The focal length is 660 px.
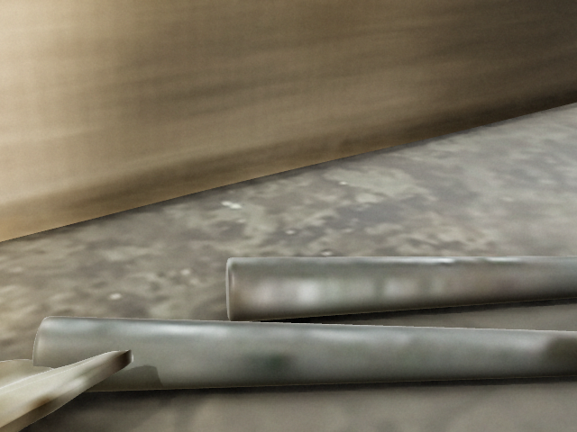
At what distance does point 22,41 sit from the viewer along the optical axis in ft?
0.66

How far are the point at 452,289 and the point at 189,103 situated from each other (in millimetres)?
120

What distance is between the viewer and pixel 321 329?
162 mm

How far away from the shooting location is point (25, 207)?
0.748 feet

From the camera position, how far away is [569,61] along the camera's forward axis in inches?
14.66

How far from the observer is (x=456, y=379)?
0.17 meters

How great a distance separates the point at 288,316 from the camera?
0.609 ft

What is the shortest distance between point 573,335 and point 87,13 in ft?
0.56

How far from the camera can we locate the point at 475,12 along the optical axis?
0.31 meters

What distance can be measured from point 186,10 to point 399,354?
0.14m

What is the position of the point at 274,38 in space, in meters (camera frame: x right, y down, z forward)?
(-0.005, -0.069, 0.255)

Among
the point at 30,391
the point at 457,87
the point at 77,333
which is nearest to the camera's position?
the point at 30,391

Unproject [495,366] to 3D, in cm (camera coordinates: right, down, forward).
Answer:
(5.1, 3.7, 16.3)

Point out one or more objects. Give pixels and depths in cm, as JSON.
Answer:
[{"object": "metal pin", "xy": [264, 293], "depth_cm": 18.0}]

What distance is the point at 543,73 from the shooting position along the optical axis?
36.3 cm

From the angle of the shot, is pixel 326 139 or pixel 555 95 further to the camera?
pixel 555 95

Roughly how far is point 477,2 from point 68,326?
243mm

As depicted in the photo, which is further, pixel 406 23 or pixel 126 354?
pixel 406 23
